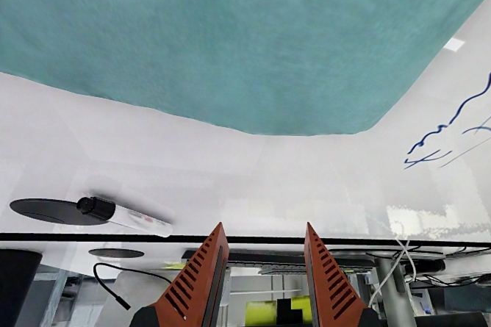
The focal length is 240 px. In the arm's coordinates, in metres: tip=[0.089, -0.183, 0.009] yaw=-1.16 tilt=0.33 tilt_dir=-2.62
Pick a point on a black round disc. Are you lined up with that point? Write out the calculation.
Black round disc: pixel (54, 211)
Going straight down, the gripper lands at: (264, 124)
Offset right in the picture ≈ -0.238 m
Offset up in the picture ≈ -0.131 m
Picture right, in the arm's axes = (cos(yaw), sin(yaw)) = (cos(-1.16), sin(-1.16)) = (0.399, -0.917)
Picture up, in the arm's axes = (-sin(yaw), cos(yaw)) = (0.917, 0.399)
Move = offset right · picture right + offset up · picture up = -0.238 · (0.399, -0.917) + (-0.131) · (0.917, 0.399) = (-0.215, 0.166) m
Target = tip + move = (0.089, -0.183) + (-0.215, 0.166) = (-0.126, -0.017) m
Distance to move = √((-0.215)² + 0.166²) = 0.272 m
Lined up (within 0.02 m)? 0.272 ≥ 0.02, so no
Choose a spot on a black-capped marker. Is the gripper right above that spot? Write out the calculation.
Black-capped marker: pixel (115, 213)
Going straight down, the gripper lands at: (264, 124)
Offset right in the picture ≈ -0.160 m
Offset up in the picture ≈ -0.116 m
Picture right, in the arm's axes = (cos(yaw), sin(yaw)) = (cos(-1.16), sin(-1.16)) = (0.399, -0.917)
Picture up, in the arm's axes = (-sin(yaw), cos(yaw)) = (0.917, 0.399)
Move = offset right · picture right + offset up · picture up = -0.160 · (0.399, -0.917) + (-0.116) · (0.917, 0.399) = (-0.170, 0.100) m
Target = tip + move = (0.089, -0.183) + (-0.170, 0.100) = (-0.081, -0.083) m
Distance to move = √((-0.170)² + 0.100²) = 0.197 m
Lined up (within 0.02 m)? 0.197 ≥ 0.02, so no
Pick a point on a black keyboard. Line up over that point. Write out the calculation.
Black keyboard: pixel (283, 262)
Going straight down, the gripper lands at: (264, 124)
Offset right in the picture ≈ 0.014 m
Offset up in the picture ≈ -0.394 m
Picture right, in the arm's axes = (cos(yaw), sin(yaw)) = (cos(-1.16), sin(-1.16)) = (0.399, -0.917)
Picture up, in the arm's axes = (-sin(yaw), cos(yaw)) = (0.917, 0.399)
Move = offset right · picture right + offset up · picture up = 0.014 · (0.399, -0.917) + (-0.394) · (0.917, 0.399) = (-0.356, -0.170) m
Target = tip + move = (0.089, -0.183) + (-0.356, -0.170) = (-0.267, -0.353) m
Distance to move = √((-0.356)² + (-0.170)²) = 0.395 m
Lined up to begin with (within 0.02 m)? 0.395 ≥ 0.02, so no
